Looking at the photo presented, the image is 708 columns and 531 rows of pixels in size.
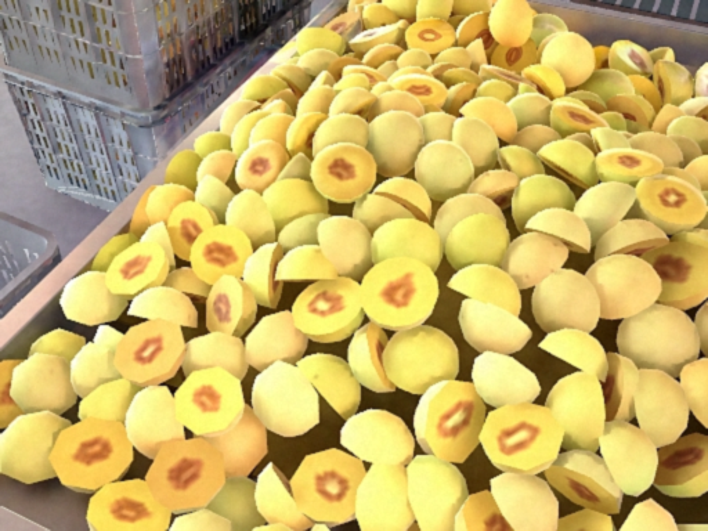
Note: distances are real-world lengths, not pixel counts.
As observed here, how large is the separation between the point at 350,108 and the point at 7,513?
480mm

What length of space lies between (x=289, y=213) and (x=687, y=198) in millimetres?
356

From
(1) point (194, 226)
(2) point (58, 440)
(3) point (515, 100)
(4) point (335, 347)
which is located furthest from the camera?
(3) point (515, 100)

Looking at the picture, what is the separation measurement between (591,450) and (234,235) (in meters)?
0.369

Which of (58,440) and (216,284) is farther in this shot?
(216,284)

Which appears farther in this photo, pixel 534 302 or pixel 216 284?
pixel 216 284

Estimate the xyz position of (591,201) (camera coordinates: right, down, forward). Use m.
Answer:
(0.207, -0.056, 0.720)

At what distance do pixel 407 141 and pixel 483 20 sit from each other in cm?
31.2

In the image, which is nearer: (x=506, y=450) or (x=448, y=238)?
(x=506, y=450)

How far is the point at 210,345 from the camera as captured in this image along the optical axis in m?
0.704

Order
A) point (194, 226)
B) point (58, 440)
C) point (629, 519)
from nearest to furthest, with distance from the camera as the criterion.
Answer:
point (629, 519), point (58, 440), point (194, 226)

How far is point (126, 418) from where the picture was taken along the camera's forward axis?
2.265 feet

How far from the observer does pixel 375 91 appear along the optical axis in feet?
2.877

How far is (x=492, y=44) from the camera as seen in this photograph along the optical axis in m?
1.039

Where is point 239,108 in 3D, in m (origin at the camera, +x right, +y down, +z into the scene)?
(-0.130, -0.179, 0.944)

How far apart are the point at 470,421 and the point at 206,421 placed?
213mm

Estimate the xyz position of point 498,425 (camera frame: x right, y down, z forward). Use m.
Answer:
(0.112, 0.124, 0.640)

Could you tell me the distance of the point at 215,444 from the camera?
683 mm

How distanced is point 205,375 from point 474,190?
29.7cm

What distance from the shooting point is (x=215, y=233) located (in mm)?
781

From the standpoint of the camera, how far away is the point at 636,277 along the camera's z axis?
2.194 ft

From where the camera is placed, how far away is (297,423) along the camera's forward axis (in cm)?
67.3

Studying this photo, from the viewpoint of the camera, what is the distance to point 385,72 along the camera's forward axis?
3.220 feet
